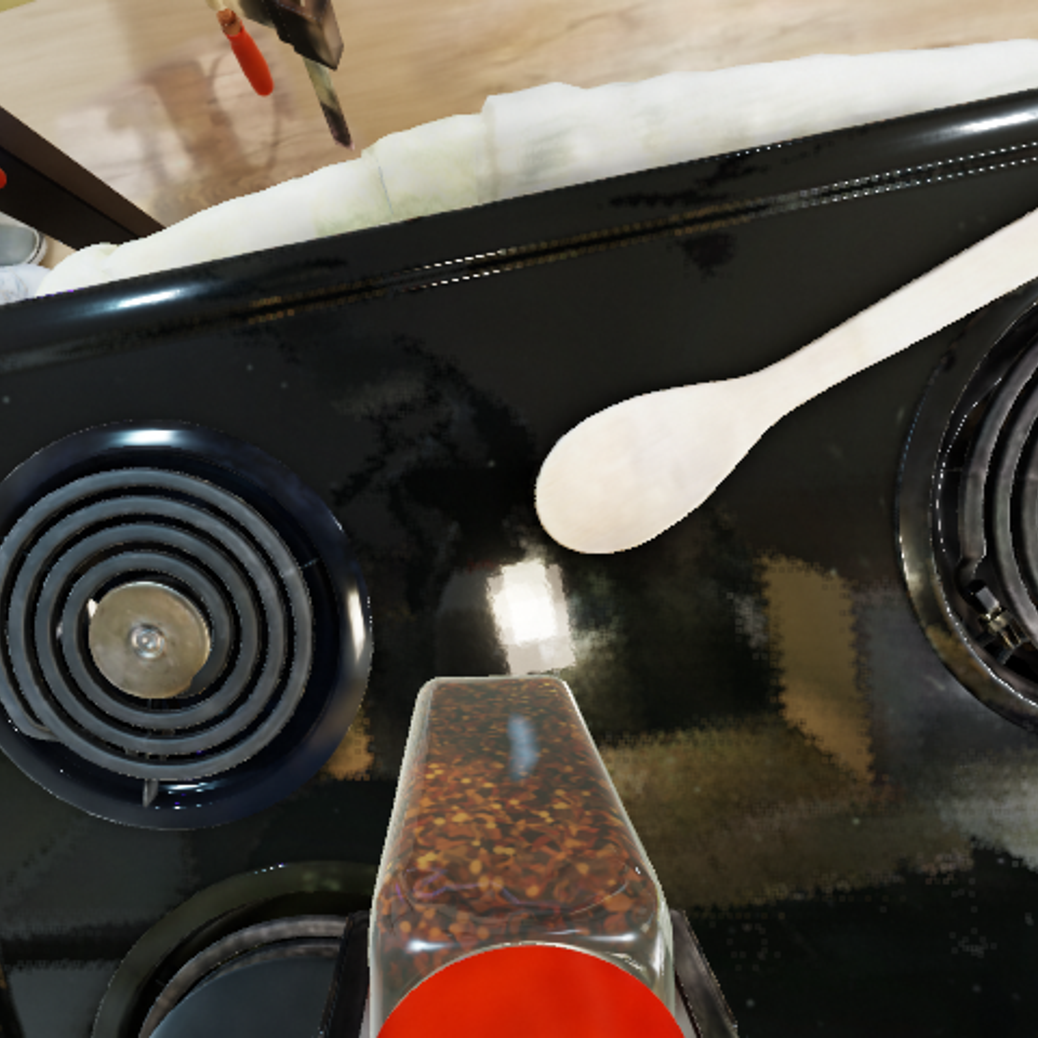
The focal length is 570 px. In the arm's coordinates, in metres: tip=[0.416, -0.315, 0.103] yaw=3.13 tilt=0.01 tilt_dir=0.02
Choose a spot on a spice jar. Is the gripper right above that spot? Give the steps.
Spice jar: pixel (498, 753)
Where the gripper would land: (497, 733)
Offset right in the image ≈ -0.002 m
Offset up in the image ≈ 0.026 m, ignoring height (the point only appears below the landing spot because of the viewpoint)
Image right, in the arm's axes = (cos(yaw), sin(yaw)) = (cos(3.13), sin(3.13)) = (-1.000, 0.012)
Image up, in the arm's axes = (-sin(yaw), cos(yaw)) = (-0.012, -1.000)
Move = offset right · image right + offset up · image up = -0.002 · (-1.000, 0.012) + 0.026 · (-0.012, -1.000) = (0.002, -0.026) m
Goal = tip + move = (0.416, -0.315) + (0.002, -0.026) = (0.418, -0.341) m
Length of the move = √(0.002² + (-0.026)²) = 0.026 m
Lined up (within 0.02 m)? 0.026 ≥ 0.02, so no
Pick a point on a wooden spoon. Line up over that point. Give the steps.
Wooden spoon: pixel (656, 442)
Where the gripper would land: (497, 733)
Offset right in the image ≈ 0.068 m
Offset up in the image ≈ 0.111 m
Image right, in the arm's axes = (cos(yaw), sin(yaw)) = (cos(3.13), sin(3.13)) = (-1.000, 0.012)
Image up, in the arm's axes = (-sin(yaw), cos(yaw)) = (-0.012, -1.000)
Move = offset right · image right + offset up · image up = 0.068 · (-1.000, 0.012) + 0.111 · (-0.012, -1.000) = (-0.069, -0.110) m
Goal = tip + move = (0.416, -0.315) + (-0.069, -0.110) = (0.347, -0.425) m
Length of the move = √((-0.069)² + (-0.110)²) = 0.130 m
Lined up before the move (within 0.02 m)? 0.130 ≥ 0.02, so no
